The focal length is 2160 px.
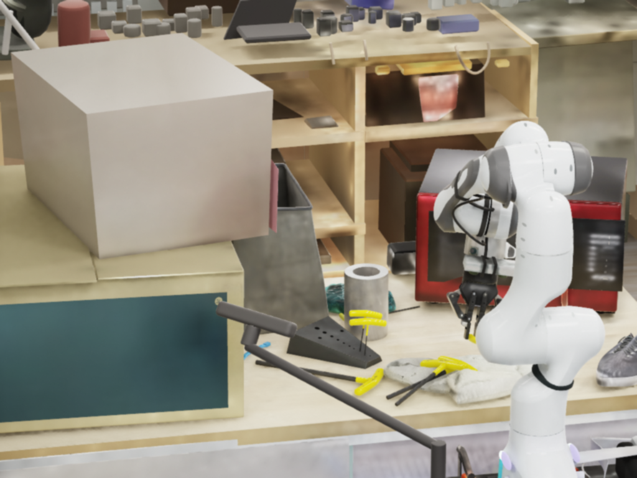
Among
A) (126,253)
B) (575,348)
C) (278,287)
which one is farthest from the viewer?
(278,287)

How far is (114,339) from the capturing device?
4.404 meters

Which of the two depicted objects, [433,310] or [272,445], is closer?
[272,445]

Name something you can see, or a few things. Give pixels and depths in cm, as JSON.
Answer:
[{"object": "large yellow-handled wrench", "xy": [367, 381], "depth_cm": 464.7}, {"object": "yellow handled wrench", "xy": [438, 363], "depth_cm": 467.5}, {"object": "greyish-beige box", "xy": [92, 117], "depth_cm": 432.9}, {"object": "black stand", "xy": [313, 341], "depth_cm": 480.5}]

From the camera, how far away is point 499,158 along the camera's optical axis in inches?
162.90

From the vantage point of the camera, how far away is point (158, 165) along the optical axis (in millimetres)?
4427

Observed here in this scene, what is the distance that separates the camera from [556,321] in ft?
13.755

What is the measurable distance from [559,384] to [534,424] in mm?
97

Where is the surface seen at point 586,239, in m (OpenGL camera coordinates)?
(0.613, -0.001, -4.941)

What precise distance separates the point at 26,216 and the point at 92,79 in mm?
354

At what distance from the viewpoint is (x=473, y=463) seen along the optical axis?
181.49 inches

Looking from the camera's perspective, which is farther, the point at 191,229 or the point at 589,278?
the point at 589,278

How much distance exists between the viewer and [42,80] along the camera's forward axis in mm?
4568

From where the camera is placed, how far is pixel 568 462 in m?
4.259

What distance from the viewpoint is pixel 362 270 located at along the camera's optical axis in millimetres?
4920

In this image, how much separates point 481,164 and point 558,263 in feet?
0.798

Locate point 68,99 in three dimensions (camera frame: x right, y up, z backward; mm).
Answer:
(-511, 285, -4416)

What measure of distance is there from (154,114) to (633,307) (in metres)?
1.346
